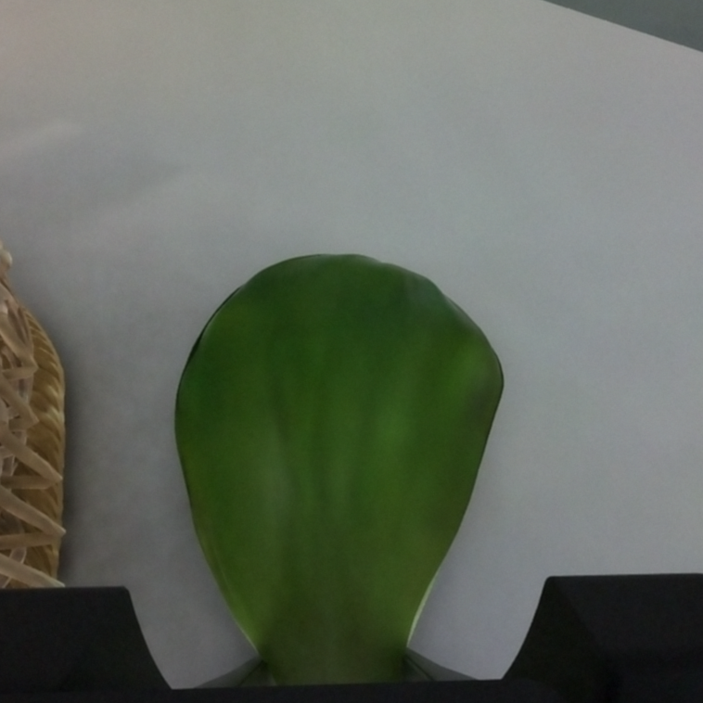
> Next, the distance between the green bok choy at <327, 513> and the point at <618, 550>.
Around 0.128 m
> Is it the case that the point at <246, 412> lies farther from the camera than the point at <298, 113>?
No
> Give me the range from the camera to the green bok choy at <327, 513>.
Around 0.118 m
